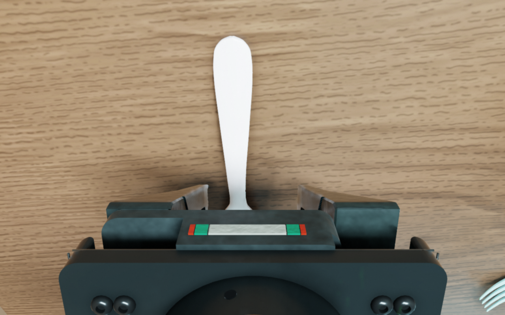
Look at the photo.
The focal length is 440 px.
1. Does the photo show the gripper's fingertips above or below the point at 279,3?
below
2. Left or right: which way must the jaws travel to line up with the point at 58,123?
left
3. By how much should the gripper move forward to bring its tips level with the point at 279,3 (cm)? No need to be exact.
1
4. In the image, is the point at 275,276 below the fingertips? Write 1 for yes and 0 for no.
1
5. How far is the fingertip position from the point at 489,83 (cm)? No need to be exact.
13
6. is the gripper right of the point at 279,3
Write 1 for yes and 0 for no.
0
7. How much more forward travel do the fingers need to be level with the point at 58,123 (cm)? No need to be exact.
3
